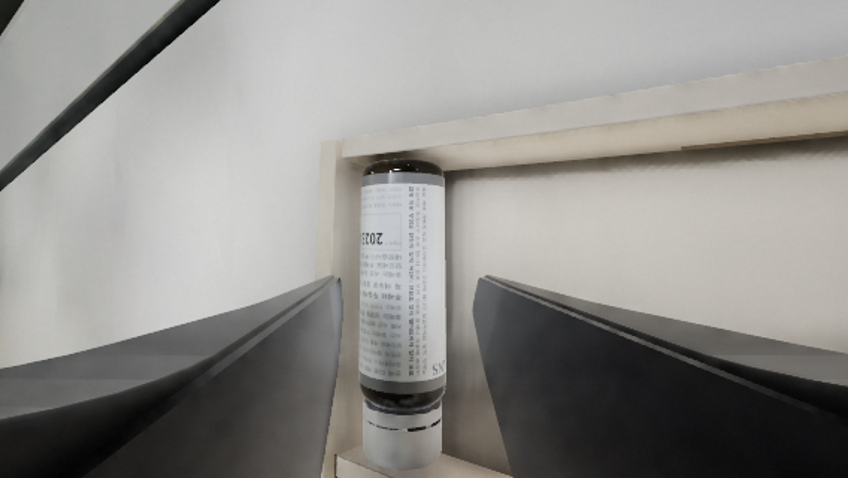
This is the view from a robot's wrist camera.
1. Lateral shift needed to align the end effector with the spot at <580, 223> (inches)?
1.7 in to the right
2. Please estimate the fingertips' distance from the bottle @ <414, 247>. [inches]
0.7 in
3. What distance lies between the spot at <147, 142> and the tips of the gripper (inches)?
8.2 in
4. how far is the spot at <114, 2> away from the gripper tips
[inches]
11.8 in
5. Would the gripper still be short of the spot at <580, 223> after advancing 2 in in the direction it points?
No
